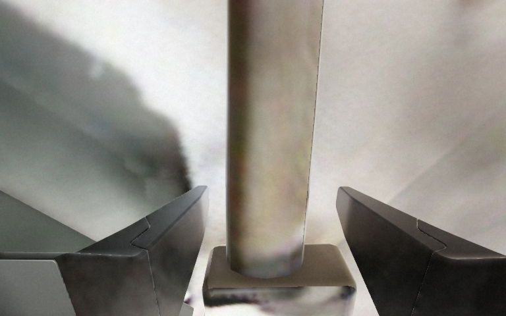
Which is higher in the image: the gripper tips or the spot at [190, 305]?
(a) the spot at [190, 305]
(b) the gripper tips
(b) the gripper tips
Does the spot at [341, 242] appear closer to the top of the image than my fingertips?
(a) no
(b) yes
(a) no
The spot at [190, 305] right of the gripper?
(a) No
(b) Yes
(a) No
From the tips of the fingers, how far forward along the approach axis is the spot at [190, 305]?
0.3 inches
